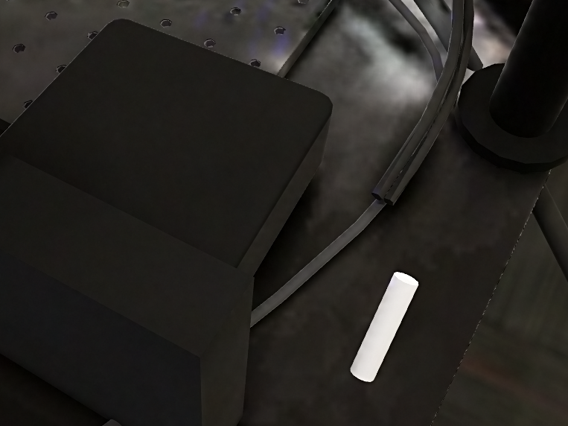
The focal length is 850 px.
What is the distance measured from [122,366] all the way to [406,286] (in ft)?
0.364

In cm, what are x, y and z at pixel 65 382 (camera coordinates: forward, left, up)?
(31.3, 8.1, -6.3)

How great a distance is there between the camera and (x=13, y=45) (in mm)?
406

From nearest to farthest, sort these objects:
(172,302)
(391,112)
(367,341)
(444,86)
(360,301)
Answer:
(172,302)
(367,341)
(360,301)
(444,86)
(391,112)

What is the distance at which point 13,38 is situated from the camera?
408 mm

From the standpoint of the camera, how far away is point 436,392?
339 millimetres

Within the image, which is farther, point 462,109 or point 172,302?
point 462,109

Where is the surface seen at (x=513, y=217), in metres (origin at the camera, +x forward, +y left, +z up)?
(0.385, -0.104, -0.002)

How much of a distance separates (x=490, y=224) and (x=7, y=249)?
0.223 metres

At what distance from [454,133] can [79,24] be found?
0.627 ft

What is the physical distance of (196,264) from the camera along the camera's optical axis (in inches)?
9.36

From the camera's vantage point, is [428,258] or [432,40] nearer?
[428,258]

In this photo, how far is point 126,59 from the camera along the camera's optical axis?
35.6cm

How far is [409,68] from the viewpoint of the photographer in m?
0.429

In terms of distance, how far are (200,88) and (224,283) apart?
13.7cm

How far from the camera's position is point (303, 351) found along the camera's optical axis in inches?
13.53

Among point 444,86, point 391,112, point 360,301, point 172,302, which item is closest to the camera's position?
point 172,302

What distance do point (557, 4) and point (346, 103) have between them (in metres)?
0.114

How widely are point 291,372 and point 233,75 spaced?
12.5 cm

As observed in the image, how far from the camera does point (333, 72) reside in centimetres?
42.4

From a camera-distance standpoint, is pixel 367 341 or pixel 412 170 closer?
pixel 367 341

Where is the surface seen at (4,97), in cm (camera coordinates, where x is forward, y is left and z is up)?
(38.9, 12.9, 5.3)

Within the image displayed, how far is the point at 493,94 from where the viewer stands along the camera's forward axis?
402mm
